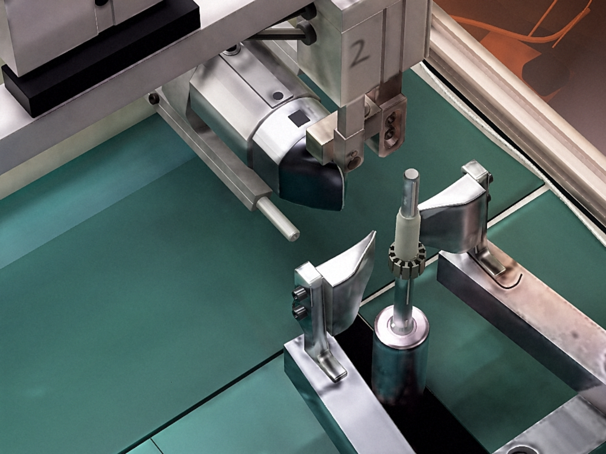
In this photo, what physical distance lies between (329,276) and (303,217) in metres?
0.186

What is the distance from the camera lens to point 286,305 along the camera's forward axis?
100.9cm

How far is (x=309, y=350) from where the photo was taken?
2.952 ft

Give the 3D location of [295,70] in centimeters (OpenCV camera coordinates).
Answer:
(-0.4, -7.5, 90.7)

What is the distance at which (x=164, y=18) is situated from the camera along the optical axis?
68.2cm

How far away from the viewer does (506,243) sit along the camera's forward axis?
103.3cm

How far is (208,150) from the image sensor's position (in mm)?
976

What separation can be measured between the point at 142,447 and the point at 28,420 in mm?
61

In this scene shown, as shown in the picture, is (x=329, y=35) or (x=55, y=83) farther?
(x=329, y=35)

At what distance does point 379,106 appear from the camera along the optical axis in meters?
0.811

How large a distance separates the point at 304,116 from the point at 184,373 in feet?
0.525

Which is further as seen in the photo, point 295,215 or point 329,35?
point 295,215

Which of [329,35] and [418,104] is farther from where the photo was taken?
[418,104]

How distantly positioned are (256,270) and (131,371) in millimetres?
90

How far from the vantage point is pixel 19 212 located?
3.421 ft

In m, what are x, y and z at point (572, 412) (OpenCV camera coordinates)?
(0.129, 0.089, 0.912)

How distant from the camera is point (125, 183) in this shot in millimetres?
1059
